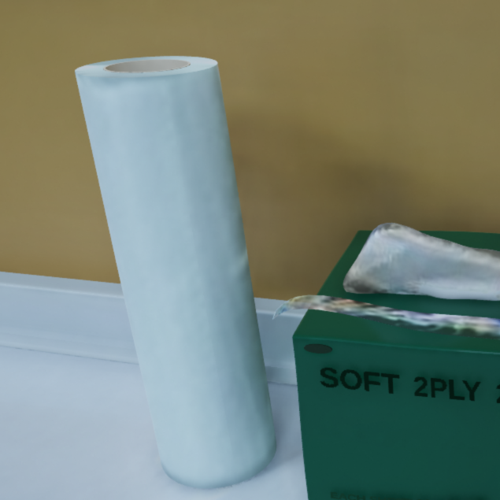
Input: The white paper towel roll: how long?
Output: I make the white paper towel roll about 22.0cm.
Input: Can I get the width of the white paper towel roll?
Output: About 6.2cm across.
